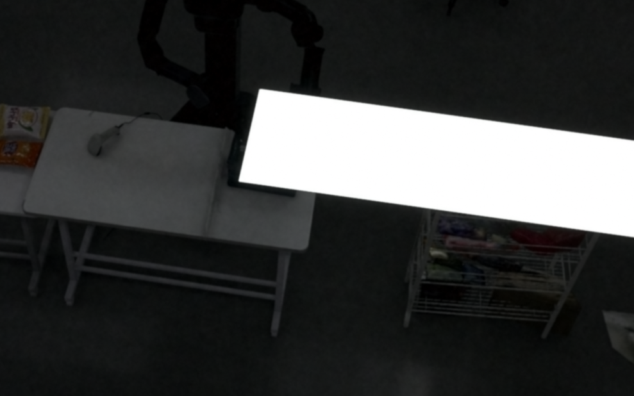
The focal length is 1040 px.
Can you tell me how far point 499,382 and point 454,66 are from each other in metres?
2.063

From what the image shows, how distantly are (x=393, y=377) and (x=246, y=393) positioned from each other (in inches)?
26.95

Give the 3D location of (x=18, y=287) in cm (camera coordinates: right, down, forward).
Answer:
(-143.0, 42.8, 496.4)

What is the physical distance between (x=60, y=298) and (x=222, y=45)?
56.20 inches

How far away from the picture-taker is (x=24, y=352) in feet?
15.589

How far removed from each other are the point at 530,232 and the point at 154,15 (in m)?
1.840

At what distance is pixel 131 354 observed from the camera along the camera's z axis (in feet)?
15.687

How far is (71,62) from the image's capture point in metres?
5.906

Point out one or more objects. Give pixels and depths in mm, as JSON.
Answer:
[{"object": "divider bar", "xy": [211, 206], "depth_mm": 4371}, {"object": "grey barcode scanner", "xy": [99, 141], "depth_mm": 4480}, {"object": "orange snack bag", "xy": [19, 153], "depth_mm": 4486}, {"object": "yellow snack bag", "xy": [8, 115], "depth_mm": 4591}, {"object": "white wire rack", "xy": [429, 241], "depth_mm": 4364}]

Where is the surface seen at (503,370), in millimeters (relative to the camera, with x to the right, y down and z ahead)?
(873, 808, 4858)

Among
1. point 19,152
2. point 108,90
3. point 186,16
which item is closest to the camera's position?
point 19,152

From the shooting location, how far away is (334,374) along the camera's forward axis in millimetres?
4787

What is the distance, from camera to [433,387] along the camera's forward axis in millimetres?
4778

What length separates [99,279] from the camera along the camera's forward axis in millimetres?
5023

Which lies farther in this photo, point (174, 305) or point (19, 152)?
point (174, 305)

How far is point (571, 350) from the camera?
16.235ft

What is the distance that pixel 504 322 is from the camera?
16.474 feet

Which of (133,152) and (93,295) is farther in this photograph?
(93,295)
